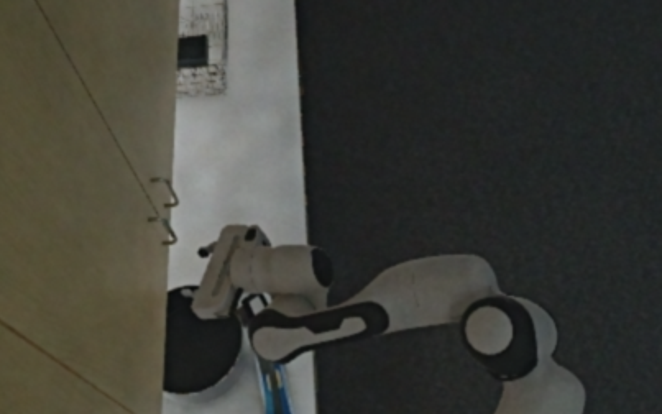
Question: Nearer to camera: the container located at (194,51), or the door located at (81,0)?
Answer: the door

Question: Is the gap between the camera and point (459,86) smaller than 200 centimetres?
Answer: no

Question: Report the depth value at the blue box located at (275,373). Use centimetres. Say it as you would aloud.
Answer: one hundred fifty-two centimetres

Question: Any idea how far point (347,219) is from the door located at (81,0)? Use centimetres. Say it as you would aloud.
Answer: one hundred eighty-two centimetres

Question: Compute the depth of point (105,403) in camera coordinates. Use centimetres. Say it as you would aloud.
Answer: ninety-two centimetres

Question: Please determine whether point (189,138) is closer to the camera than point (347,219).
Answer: yes

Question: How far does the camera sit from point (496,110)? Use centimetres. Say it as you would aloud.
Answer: two hundred eighty-eight centimetres

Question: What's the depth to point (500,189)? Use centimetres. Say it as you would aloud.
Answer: two hundred seventy-one centimetres

